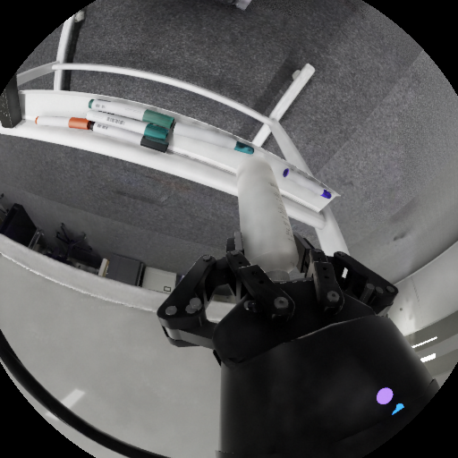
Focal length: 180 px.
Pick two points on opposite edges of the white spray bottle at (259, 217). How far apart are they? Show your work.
True span ≈ 4.5 cm
Opposite edges: (239, 223), (286, 210)
Span in the image = sqrt((286 - 239)^2 + (223 - 210)^2) = 49 px
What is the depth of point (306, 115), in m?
0.85
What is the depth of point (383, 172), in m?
1.10
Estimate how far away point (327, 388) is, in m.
0.02
